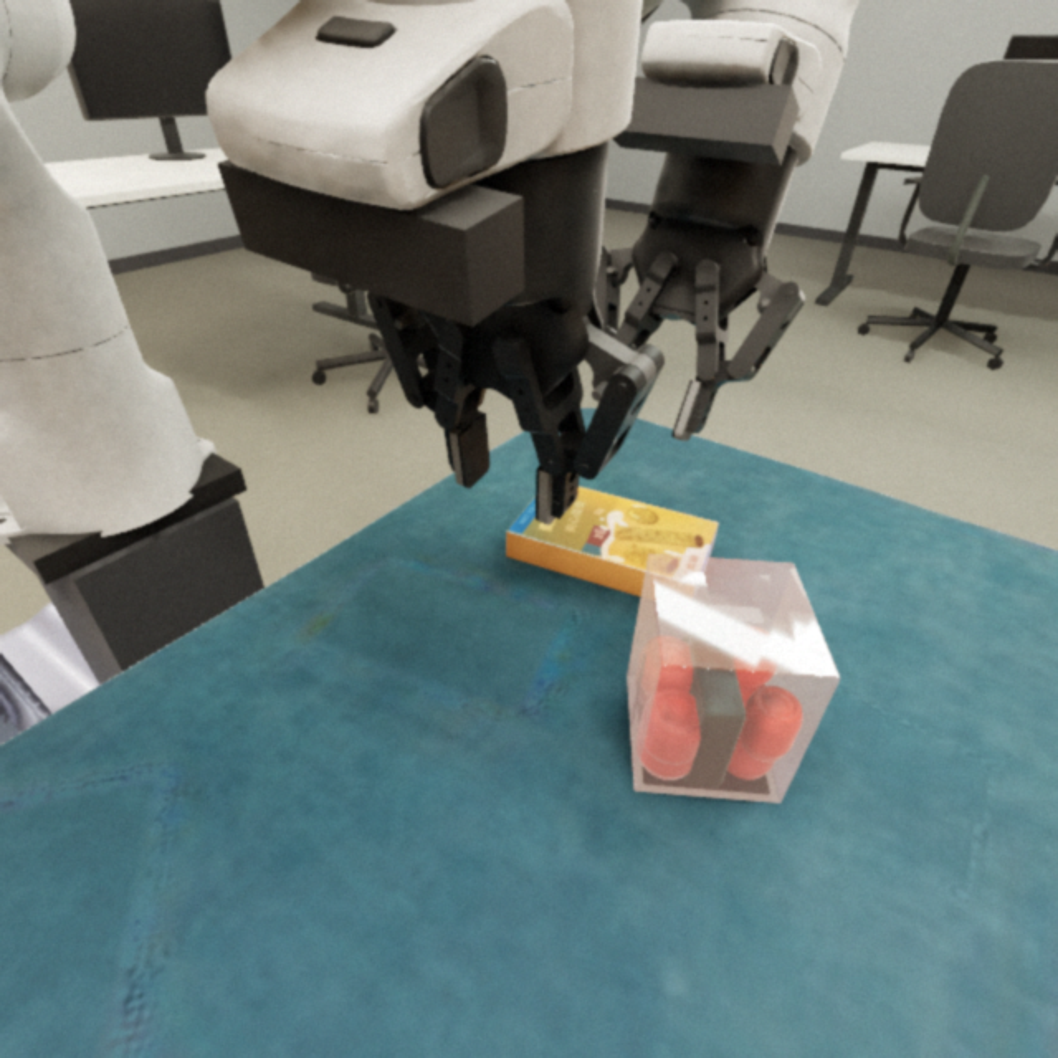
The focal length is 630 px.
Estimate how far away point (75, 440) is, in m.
0.47
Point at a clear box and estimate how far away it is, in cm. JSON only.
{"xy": [748, 638], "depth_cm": 30.6}
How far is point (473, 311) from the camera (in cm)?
16.6
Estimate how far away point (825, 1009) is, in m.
0.28
